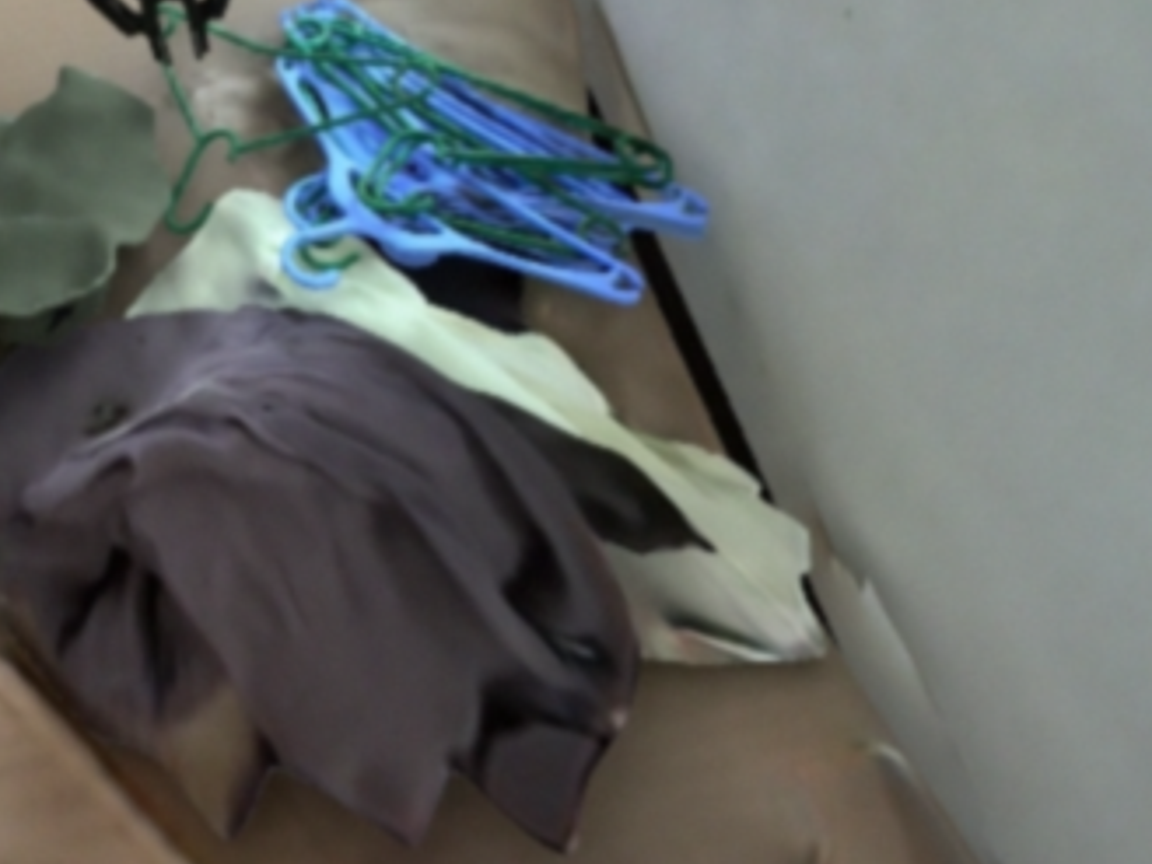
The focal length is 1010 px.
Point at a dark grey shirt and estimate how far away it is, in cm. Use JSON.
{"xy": [225, 501], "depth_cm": 65.2}
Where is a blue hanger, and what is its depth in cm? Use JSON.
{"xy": [593, 285], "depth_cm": 80.9}
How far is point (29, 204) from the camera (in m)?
0.865
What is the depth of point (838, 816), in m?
0.668
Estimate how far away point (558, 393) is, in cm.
76.9
